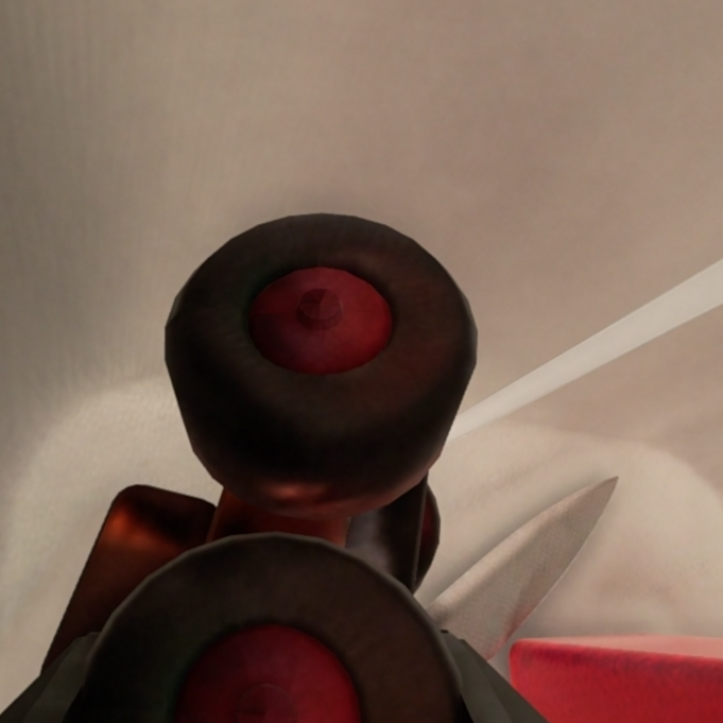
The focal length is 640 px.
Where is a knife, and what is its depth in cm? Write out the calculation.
Pixel: (481, 595)
Edge pixels: (511, 535), (557, 581)
Span in the image = √((557 - 511)² + (581 - 535)²) = 65 px
Real span ≈ 1.9 cm
Depth = focal length · real span / span in the image = 640 · 1.9 / 65 = 18.7 cm
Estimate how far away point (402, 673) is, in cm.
6.1
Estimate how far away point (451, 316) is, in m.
0.077
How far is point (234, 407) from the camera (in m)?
0.072
